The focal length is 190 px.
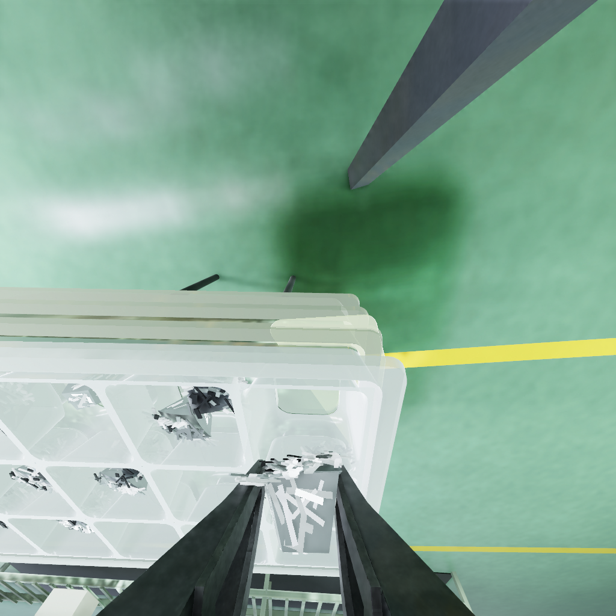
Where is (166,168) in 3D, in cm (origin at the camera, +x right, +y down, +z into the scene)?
(-44.2, -43.8, 59.9)

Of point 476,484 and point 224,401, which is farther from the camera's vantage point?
point 476,484

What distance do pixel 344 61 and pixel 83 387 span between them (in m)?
0.846

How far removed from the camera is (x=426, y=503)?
4.165 ft

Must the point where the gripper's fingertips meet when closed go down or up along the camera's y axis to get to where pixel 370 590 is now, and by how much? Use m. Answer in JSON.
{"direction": "up", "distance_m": 0.022}

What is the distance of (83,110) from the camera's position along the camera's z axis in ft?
1.809

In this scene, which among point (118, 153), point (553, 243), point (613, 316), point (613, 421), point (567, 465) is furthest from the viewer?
point (567, 465)

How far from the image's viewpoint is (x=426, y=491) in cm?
122.0

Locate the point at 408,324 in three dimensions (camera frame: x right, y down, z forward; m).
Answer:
(0.412, 0.068, 0.782)

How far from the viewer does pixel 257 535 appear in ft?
0.299

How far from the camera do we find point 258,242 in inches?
26.58

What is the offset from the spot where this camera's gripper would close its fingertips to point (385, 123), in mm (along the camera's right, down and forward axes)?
(121, -371, 177)

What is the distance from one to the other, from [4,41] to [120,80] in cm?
29.3

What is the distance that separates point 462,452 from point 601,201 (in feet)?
4.065

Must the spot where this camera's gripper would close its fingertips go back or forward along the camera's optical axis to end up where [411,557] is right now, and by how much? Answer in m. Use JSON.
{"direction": "back", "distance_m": 0.055}

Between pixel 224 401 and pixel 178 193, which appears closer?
pixel 224 401

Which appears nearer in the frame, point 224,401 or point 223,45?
point 224,401

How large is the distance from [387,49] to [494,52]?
0.605 m

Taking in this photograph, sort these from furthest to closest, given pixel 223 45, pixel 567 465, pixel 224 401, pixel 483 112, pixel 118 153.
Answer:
pixel 567 465, pixel 118 153, pixel 483 112, pixel 223 45, pixel 224 401

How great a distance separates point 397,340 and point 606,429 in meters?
1.256

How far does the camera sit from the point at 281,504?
0.282ft

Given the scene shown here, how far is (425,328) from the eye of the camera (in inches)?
30.99

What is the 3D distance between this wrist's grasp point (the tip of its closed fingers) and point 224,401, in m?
0.101

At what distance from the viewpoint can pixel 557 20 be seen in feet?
0.400

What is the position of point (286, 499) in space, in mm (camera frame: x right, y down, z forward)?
(-10, 87, 86)

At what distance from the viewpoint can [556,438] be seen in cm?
101.0

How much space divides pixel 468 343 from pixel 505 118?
74.7 cm
